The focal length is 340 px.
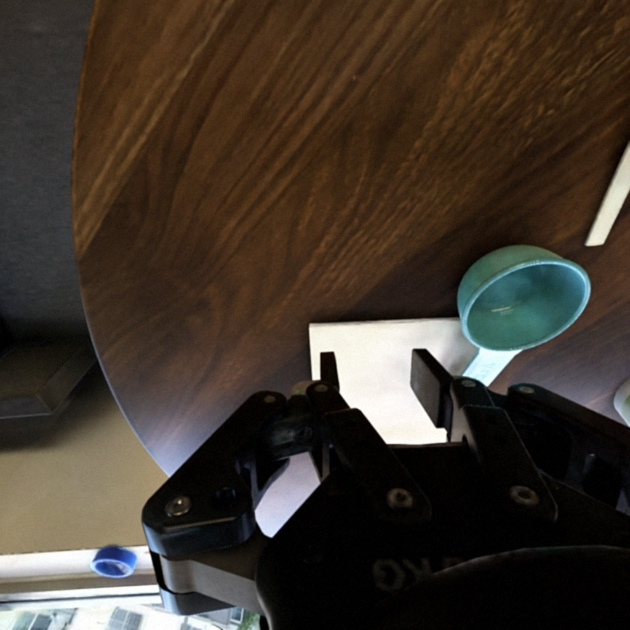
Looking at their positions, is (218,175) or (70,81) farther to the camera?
(70,81)

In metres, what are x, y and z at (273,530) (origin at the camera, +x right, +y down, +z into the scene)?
(-0.045, 0.235, 0.366)

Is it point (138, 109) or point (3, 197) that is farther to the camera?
point (3, 197)

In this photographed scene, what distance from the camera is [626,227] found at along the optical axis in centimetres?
18.5

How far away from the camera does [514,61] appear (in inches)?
5.73

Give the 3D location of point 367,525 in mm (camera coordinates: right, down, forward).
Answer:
(11, 44, 70)

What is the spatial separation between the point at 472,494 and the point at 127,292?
0.21 metres

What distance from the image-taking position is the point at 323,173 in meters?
0.17

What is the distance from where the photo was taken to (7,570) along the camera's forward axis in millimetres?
846

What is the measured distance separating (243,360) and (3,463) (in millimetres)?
1278

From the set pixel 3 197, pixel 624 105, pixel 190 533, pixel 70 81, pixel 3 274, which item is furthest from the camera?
pixel 3 274

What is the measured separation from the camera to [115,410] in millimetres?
1177

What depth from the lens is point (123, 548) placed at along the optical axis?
31.19 inches

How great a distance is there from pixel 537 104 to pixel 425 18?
64mm

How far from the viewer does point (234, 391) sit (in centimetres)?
25.2

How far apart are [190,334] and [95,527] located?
0.93 metres

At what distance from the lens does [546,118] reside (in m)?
0.16

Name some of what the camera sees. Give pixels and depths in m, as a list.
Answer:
- blue scoop (536, 282): 0.197 m
- blue tape roll (126, 555): 0.787 m
- off-white spoon (602, 226): 0.182 m
